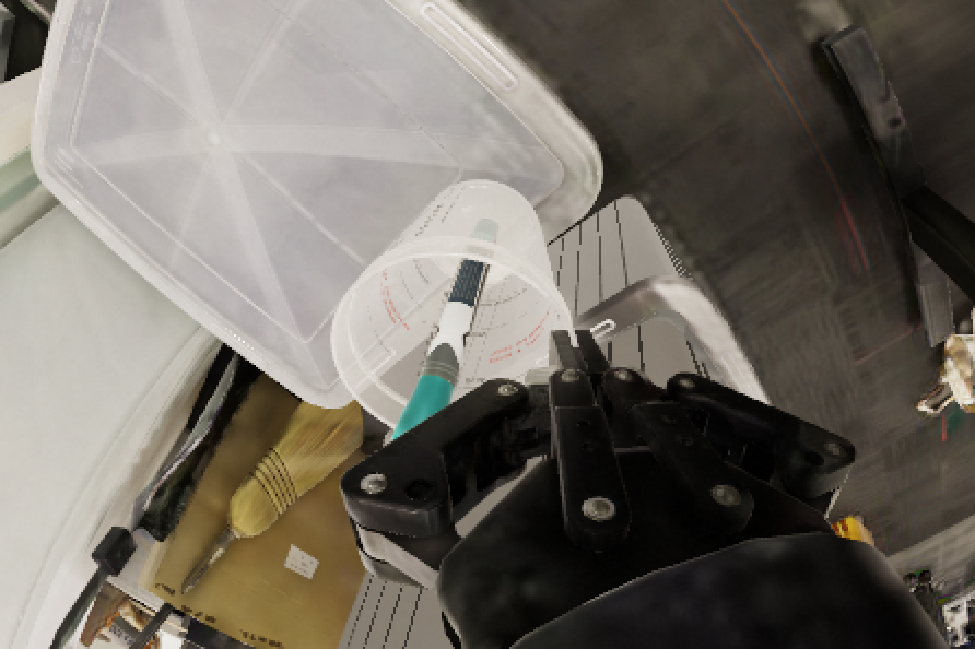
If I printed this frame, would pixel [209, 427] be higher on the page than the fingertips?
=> No.
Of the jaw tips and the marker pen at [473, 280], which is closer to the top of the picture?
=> The marker pen at [473, 280].
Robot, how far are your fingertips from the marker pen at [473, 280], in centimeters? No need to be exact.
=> 6 cm.
